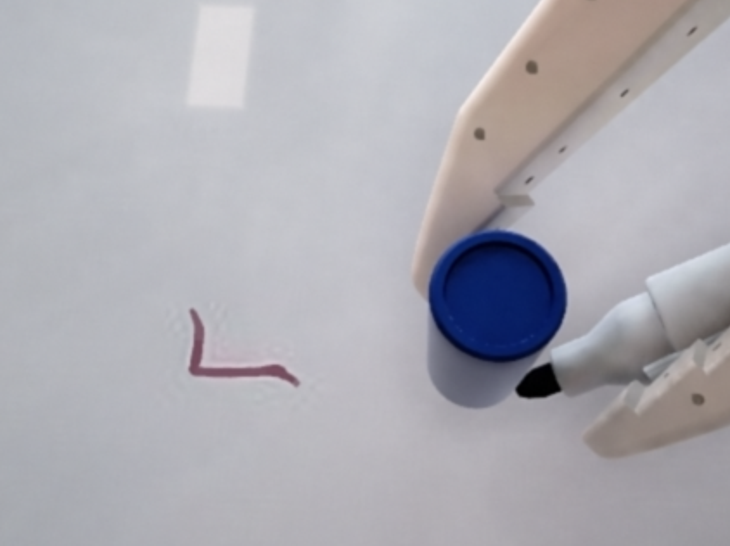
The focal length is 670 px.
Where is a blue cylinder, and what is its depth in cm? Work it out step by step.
Location: (480, 337)
Edges: (427, 319), (561, 319)
Span in the image = 561 - 427 = 134 px
True span ≈ 1.6 cm
Depth = focal length * true span / span in the image = 670 * 1.6 / 134 = 8.0 cm
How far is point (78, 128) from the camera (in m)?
0.151
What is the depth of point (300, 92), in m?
0.154
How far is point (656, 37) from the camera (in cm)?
7.3
